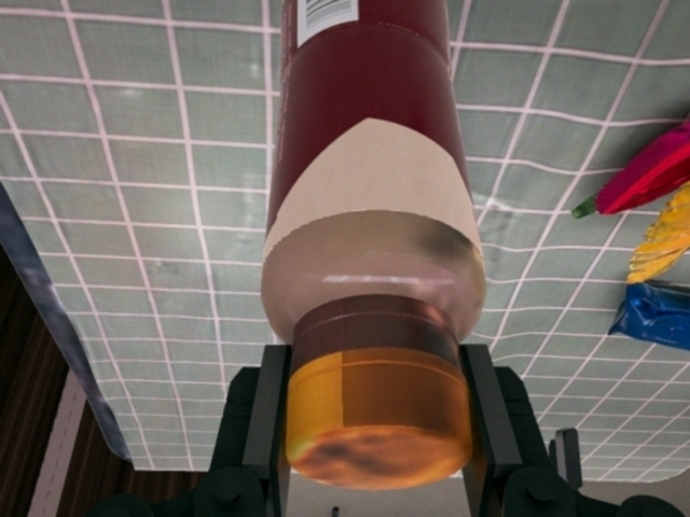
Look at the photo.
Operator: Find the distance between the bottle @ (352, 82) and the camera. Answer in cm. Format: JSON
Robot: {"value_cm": 16.8}
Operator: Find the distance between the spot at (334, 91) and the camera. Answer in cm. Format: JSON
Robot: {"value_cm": 16.8}
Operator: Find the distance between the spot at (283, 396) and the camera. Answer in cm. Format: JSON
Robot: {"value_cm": 13.6}
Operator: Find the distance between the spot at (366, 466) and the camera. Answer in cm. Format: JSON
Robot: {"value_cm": 13.7}
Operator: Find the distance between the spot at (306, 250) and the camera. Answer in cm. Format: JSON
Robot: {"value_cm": 14.1}
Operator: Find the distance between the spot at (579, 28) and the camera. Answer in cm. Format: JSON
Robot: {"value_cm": 31.8}
